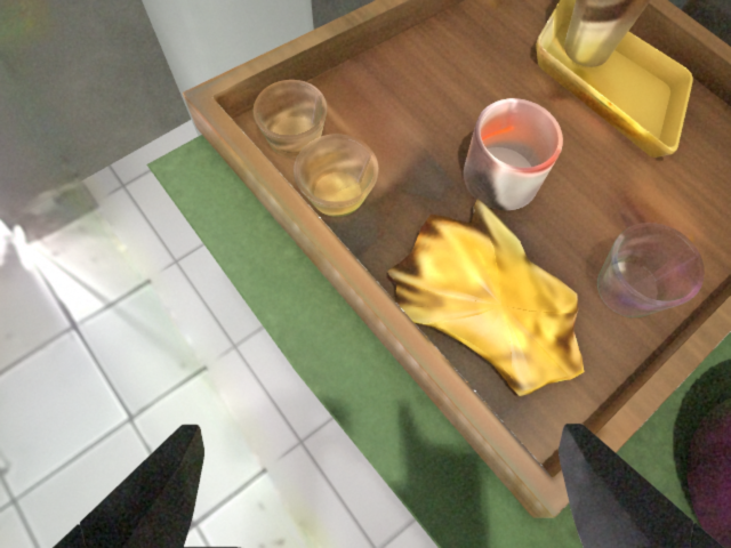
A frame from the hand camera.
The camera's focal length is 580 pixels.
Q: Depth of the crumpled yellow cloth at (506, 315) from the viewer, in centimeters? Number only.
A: 41.1
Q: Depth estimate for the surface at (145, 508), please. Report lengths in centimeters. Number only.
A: 10.9
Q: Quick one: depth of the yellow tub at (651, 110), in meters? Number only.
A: 0.507
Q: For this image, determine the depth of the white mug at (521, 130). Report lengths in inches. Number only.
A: 18.2
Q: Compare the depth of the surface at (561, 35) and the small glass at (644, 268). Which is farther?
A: surface at (561, 35)
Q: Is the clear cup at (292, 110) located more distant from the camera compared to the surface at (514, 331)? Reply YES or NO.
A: YES
